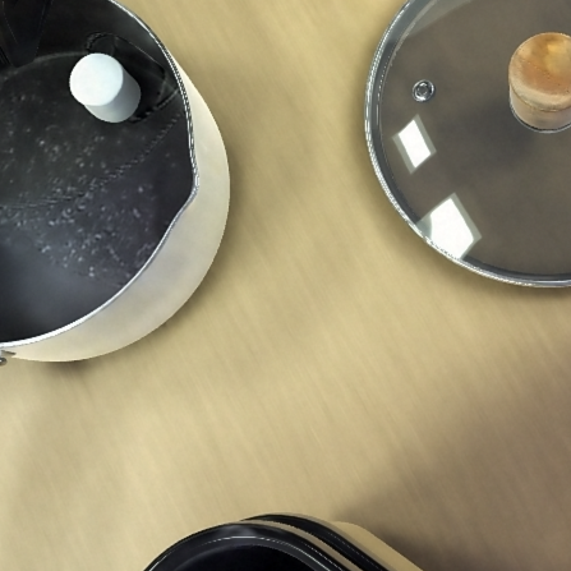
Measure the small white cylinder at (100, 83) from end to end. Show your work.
Real size: about 3.6 cm
Edges: (79, 62), (132, 114)
Apparent size = sqrt((132 - 79)^2 + (114 - 62)^2) = 74 px
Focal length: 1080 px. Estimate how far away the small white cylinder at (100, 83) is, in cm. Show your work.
Distance = focal length * real size / apparent size = 1080 * 3.6 / 74 = 52.5 cm
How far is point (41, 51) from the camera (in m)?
0.545
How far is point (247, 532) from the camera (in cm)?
28.3
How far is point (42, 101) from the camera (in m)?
0.544
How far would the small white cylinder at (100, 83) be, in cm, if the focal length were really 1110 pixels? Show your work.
Distance = focal length * real size / apparent size = 1110 * 3.6 / 74 = 54.0 cm
